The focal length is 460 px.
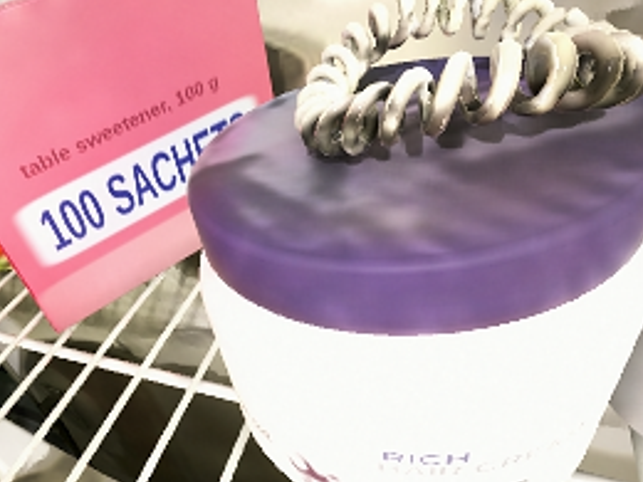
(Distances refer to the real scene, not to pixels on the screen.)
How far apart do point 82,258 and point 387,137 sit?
0.516 ft

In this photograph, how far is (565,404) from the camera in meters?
0.098

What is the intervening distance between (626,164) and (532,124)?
2.0cm

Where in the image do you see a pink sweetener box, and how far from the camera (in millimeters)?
(82, 223), 181 millimeters

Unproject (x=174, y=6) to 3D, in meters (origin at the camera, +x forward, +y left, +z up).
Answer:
(0.181, 0.060, 0.093)

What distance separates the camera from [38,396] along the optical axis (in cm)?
97.5

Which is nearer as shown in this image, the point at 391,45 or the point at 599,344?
the point at 599,344

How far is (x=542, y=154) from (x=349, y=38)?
0.173ft

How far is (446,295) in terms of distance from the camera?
0.079 m

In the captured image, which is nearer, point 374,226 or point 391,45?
point 374,226

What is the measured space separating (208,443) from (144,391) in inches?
6.41

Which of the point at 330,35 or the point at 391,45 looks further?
the point at 330,35

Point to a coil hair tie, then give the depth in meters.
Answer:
(614, 65), 0.079 meters

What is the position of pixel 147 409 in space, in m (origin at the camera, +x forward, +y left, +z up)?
(0.817, 0.341, -0.329)

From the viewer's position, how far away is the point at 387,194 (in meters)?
0.092

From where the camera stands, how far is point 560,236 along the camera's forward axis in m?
0.079

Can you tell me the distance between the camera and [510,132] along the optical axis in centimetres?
10.5

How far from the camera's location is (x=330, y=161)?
0.106 metres

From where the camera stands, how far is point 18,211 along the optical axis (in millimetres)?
160
